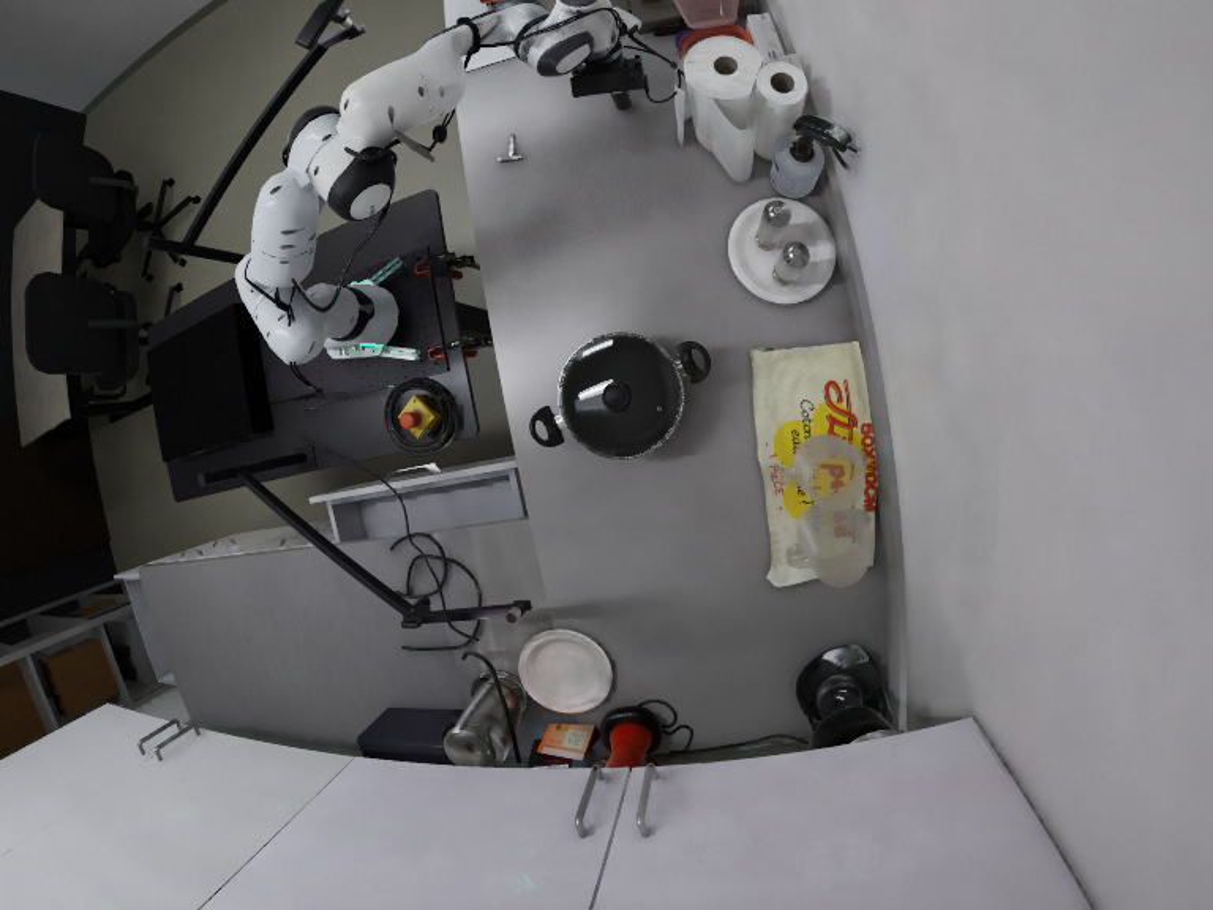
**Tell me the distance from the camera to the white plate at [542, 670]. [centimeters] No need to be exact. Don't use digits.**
one hundred thirty-one centimetres

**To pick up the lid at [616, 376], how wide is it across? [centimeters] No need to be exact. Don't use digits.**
twenty-four centimetres

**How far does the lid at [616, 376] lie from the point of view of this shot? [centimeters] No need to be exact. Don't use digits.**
one hundred six centimetres

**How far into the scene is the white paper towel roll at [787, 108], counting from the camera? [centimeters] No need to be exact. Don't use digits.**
eighty-one centimetres

